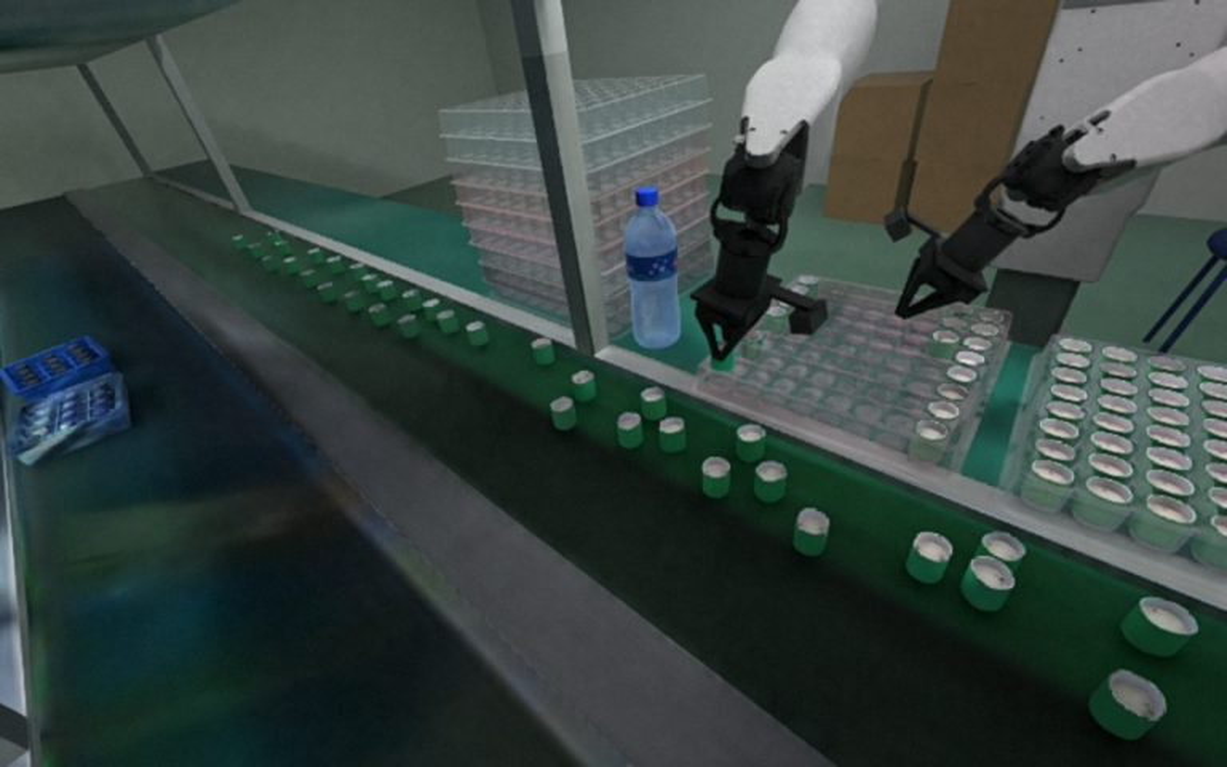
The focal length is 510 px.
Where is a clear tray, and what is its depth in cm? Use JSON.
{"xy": [887, 395], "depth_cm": 60.6}
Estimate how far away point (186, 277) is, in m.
1.347
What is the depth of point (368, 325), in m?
1.014
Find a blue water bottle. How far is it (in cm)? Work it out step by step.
Location: (655, 240)
Edges: (628, 279), (677, 274)
Apparent span = sqrt((677 - 628)^2 + (279 - 274)^2) = 49 px
Real span ≈ 7.0 cm
Depth = focal length * real span / apparent span = 510 * 7.0 / 49 = 72.9 cm
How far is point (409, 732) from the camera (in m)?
0.405
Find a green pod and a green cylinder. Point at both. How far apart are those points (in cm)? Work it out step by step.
Green pod: pixel (1144, 703), depth ≈ 34.3 cm
Green cylinder: pixel (994, 577), depth ≈ 42.5 cm
Offset across the image ≈ 6.7 cm
Depth offset = 42.5 - 34.3 = 8.2 cm
Straight-line distance = sqrt(offset across the image^2 + depth offset^2) = sqrt(6.7^2 + 8.2^2) = 10.6 cm
